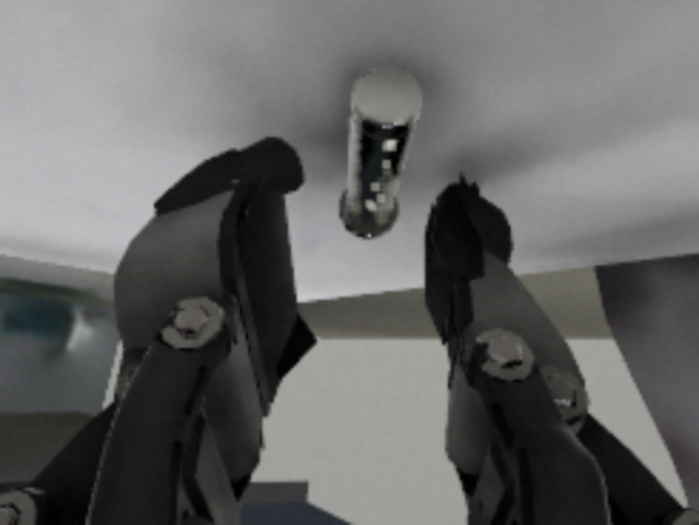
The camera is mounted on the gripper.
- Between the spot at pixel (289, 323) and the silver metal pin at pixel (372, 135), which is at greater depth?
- That's the spot at pixel (289, 323).
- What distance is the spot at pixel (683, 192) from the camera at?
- Close to 5.0 inches.
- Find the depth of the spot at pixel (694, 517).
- Close to 3.0 inches.
